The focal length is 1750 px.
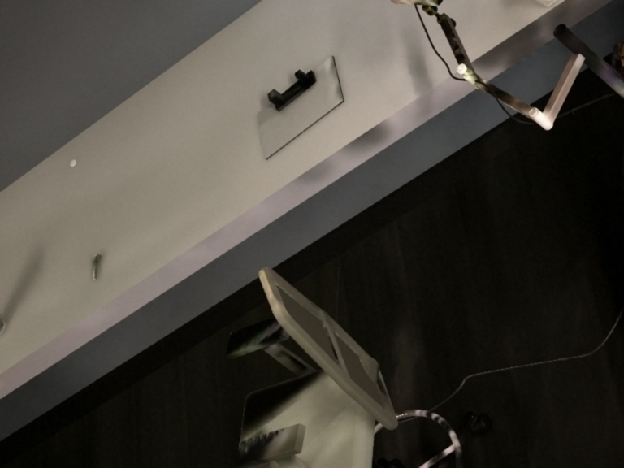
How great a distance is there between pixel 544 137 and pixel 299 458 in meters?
1.585

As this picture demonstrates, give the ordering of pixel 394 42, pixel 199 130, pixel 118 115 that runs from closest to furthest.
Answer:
pixel 394 42, pixel 199 130, pixel 118 115

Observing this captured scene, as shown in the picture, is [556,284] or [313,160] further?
[556,284]

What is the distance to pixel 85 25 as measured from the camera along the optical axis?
5267mm

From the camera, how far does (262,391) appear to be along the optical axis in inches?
196.22

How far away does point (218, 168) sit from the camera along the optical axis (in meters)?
5.010

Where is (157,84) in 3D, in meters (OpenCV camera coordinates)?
(-0.480, -0.465, 5.438)

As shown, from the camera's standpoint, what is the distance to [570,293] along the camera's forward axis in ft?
17.531

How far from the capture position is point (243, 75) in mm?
5139

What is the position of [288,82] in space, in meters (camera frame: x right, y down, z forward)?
(-0.066, -0.429, 4.969)

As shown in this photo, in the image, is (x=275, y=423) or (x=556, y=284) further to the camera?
(x=556, y=284)

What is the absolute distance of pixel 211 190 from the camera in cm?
498.2

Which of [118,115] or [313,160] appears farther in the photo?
[118,115]

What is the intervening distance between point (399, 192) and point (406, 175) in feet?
0.239

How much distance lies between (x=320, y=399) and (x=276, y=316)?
0.544 meters

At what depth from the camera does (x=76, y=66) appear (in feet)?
17.681

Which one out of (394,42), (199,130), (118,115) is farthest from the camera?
(118,115)

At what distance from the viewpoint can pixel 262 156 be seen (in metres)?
4.894

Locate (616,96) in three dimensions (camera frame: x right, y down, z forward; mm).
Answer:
(971, -440, 5599)

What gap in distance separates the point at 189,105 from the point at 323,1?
0.538 meters

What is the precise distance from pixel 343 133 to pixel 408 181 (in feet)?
4.155

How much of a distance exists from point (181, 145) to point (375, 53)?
2.435ft

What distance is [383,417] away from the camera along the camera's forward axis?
14.959ft
